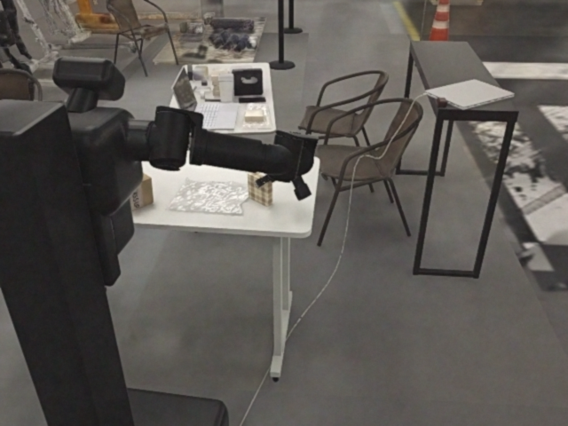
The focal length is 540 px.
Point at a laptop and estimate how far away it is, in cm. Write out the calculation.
Location: (183, 91)
Opposite edges: (174, 83), (235, 125)
Size in the image = √((235 − 174)² + (125 − 83)²) = 74 px
Physical size ≈ 37.4 cm
Distance from the camera = focal length × physical size / size in the image = 540 × 37.4 / 74 = 272.9 cm
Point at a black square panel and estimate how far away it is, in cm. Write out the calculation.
Location: (246, 79)
Opposite edges: (247, 68), (247, 95)
Size in the image = 95 − 68 = 27 px
Physical size ≈ 15.8 cm
Distance from the camera = focal length × physical size / size in the image = 540 × 15.8 / 27 = 316.0 cm
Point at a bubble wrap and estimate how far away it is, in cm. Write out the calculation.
Location: (209, 202)
Opposite edges: (176, 193), (246, 198)
Size in the image = √((246 − 176)² + (198 − 193)²) = 70 px
Physical size ≈ 26.6 cm
Distance from the camera = focal length × physical size / size in the image = 540 × 26.6 / 70 = 205.2 cm
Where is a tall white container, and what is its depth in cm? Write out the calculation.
Location: (227, 85)
Opposite edges: (225, 73), (226, 101)
Size in the image = √((226 − 225)² + (101 − 73)²) = 28 px
Physical size ≈ 16.2 cm
Distance from the camera = focal length × physical size / size in the image = 540 × 16.2 / 28 = 312.4 cm
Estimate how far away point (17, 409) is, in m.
2.17
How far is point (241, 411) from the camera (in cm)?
215.6
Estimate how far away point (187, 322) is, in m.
2.58
